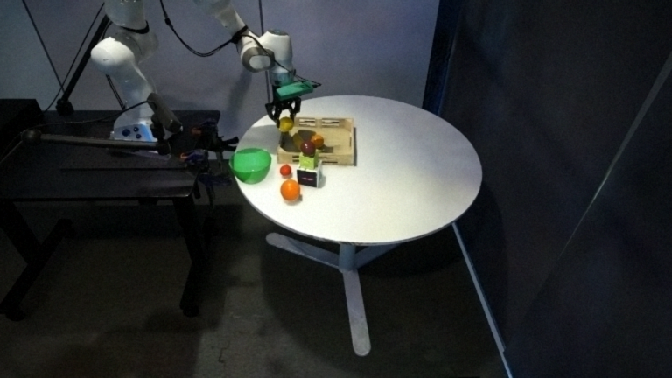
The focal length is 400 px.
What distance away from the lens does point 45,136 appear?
0.967m

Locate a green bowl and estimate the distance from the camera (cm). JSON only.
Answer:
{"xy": [254, 169], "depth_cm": 154.5}

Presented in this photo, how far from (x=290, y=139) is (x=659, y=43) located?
1233mm

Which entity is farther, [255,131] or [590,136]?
[255,131]

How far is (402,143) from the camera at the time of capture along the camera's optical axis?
171.7 cm

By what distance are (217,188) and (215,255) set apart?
576 mm

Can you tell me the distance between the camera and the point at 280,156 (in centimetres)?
156.4

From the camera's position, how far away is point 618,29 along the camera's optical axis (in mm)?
1096

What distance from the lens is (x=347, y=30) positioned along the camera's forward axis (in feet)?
7.535

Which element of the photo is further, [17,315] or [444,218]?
[17,315]

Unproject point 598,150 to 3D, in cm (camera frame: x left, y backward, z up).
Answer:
(-76.9, -118.2, 11.2)

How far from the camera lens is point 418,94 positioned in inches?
101.42

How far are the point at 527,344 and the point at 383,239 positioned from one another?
2.636 ft

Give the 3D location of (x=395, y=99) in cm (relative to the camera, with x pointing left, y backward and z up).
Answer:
(-37.9, -258.8, 57.6)

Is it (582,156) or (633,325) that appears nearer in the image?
(633,325)

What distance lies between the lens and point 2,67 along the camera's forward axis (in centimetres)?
234.6

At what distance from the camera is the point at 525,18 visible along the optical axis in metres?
1.568

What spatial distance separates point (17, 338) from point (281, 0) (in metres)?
2.060
